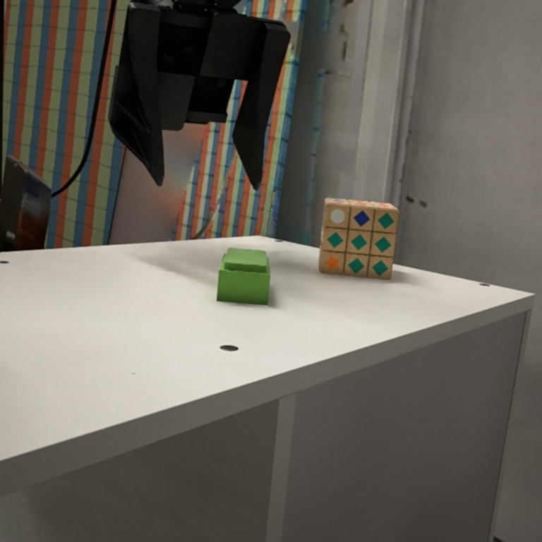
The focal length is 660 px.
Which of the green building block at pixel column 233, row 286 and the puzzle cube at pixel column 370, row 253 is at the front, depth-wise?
green building block
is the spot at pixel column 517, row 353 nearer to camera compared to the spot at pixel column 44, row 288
No
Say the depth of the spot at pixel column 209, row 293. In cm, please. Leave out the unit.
41.8
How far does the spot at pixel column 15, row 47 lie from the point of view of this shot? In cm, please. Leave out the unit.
138.3
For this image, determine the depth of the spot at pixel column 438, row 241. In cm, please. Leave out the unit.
92.5
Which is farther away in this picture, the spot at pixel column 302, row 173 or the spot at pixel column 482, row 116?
spot at pixel column 302, row 173
